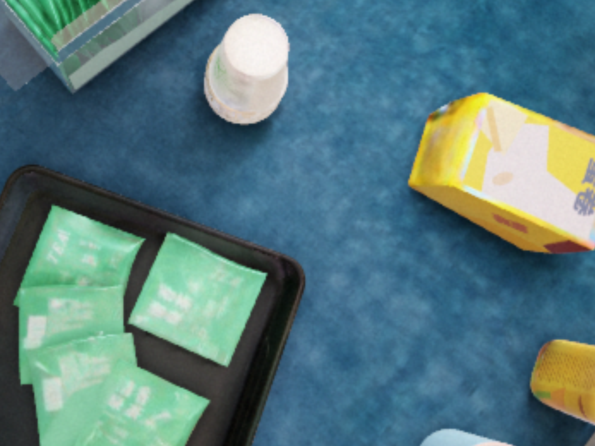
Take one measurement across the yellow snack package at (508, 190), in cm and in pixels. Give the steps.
Actual size ≈ 11.4 cm
Endpoints: (492, 232), (538, 115)
Size in the image = √((538 − 492)² + (232 − 115)²) = 126 px
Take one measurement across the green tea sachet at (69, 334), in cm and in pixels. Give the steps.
Actual size ≈ 8.6 cm
Endpoints: (18, 334), (120, 334)
Size in the image = 120 − 18 = 102 px
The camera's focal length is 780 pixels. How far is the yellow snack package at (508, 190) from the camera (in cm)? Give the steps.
Distance = focal length × actual size / size in the image = 780 × 11.4 / 126 = 70.6 cm
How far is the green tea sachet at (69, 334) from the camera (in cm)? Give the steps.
Distance = focal length × actual size / size in the image = 780 × 8.6 / 102 = 65.8 cm
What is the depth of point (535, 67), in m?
0.754
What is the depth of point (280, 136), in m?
0.725
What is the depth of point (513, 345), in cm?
70.7
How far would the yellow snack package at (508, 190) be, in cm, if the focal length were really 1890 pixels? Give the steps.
Distance = focal length × actual size / size in the image = 1890 × 11.4 / 126 = 171.0 cm
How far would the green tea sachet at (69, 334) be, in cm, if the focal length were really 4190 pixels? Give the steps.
Distance = focal length × actual size / size in the image = 4190 × 8.6 / 102 = 353.3 cm
